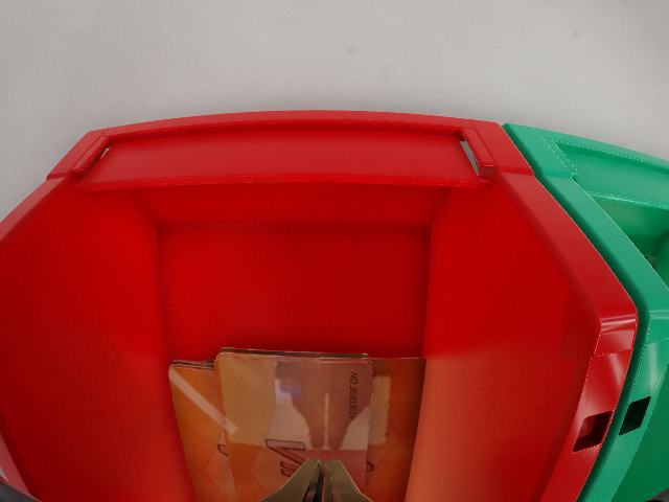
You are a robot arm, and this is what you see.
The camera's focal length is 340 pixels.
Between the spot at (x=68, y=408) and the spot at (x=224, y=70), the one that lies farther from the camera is the spot at (x=224, y=70).
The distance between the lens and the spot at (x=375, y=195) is 0.094 metres.
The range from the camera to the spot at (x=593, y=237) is 0.047 metres.
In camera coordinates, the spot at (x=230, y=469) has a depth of 0.113 metres.
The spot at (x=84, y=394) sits 0.067 metres from the camera.
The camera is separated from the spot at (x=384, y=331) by 0.115 metres.
